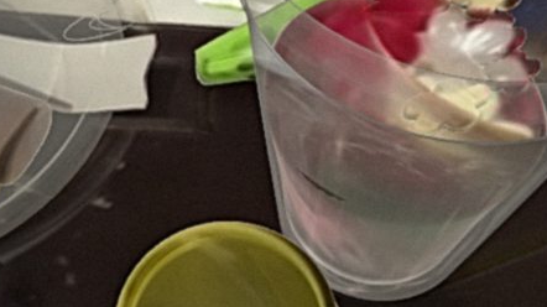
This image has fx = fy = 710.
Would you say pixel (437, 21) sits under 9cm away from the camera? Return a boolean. False
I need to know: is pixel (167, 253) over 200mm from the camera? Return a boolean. False
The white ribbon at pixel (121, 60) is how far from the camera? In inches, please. 7.2in.
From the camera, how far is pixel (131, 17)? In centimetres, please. 21.3cm.
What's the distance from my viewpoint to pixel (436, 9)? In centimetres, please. 13.6cm.
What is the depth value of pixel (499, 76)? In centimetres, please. 12.7cm.
